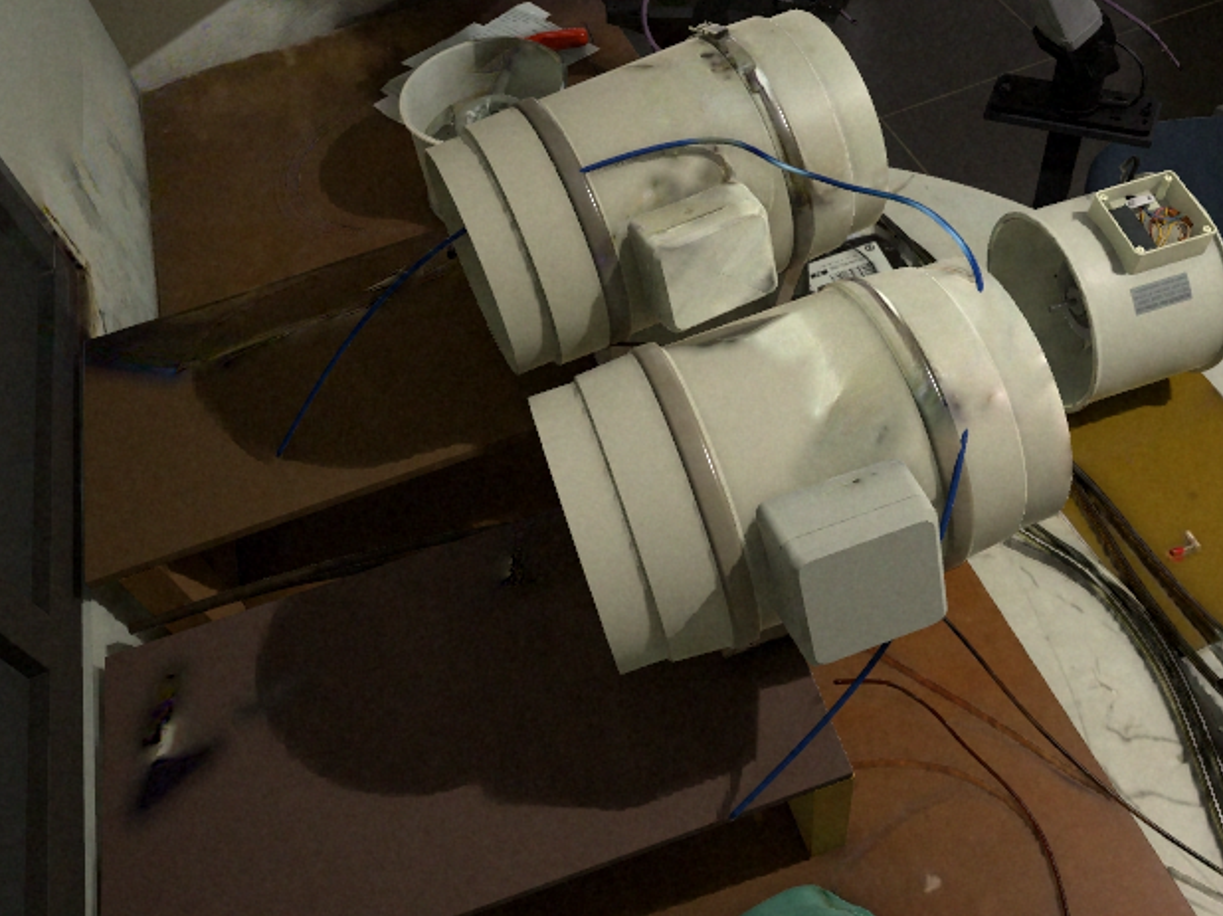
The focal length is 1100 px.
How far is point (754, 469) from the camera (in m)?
0.647
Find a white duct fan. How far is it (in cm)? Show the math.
Position in the image: (721, 521)
Edges: (580, 555), (1060, 395)
Apparent span = √((1060 − 580)² + (555 − 395)²) = 506 px
Actual span ≈ 30.5 cm
Distance = focal length × actual span / apparent span = 1100 × 30.5 / 506 = 66.3 cm
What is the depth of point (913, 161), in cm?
254.2
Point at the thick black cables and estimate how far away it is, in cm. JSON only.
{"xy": [1093, 515], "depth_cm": 106.6}
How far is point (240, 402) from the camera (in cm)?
99.4
